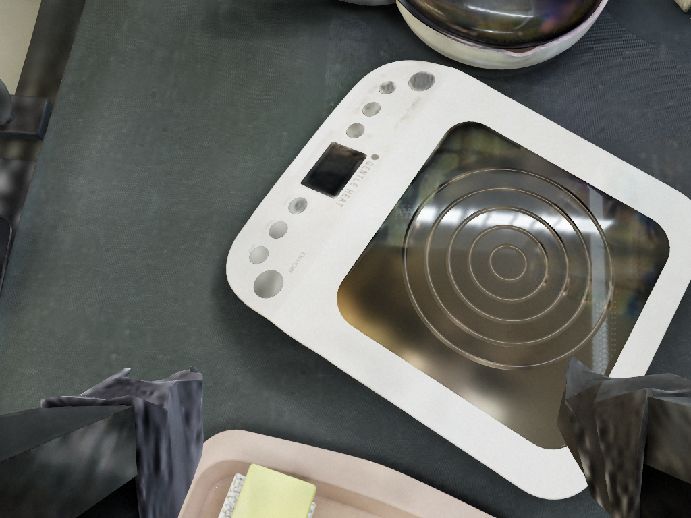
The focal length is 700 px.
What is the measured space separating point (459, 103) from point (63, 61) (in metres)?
0.215

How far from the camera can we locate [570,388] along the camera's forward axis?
0.113 meters

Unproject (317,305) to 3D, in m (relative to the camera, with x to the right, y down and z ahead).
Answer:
(-0.012, 0.020, 0.296)

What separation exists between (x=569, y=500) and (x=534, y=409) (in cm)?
5.3

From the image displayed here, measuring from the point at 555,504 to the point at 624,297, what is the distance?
0.094 metres

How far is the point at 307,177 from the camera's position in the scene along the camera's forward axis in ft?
1.073

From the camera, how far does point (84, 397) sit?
0.306 feet

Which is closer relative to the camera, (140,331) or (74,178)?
(140,331)

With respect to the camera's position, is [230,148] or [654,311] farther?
[230,148]

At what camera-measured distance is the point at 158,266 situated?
0.337 meters

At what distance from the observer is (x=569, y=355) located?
28.9 centimetres

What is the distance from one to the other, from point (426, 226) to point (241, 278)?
85mm

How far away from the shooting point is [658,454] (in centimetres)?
9.2

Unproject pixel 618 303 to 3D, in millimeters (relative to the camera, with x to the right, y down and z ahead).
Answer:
(117, 19, 298)

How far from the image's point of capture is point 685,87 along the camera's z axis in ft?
1.231

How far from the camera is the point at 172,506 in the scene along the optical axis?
0.102m

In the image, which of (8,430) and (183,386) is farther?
(183,386)
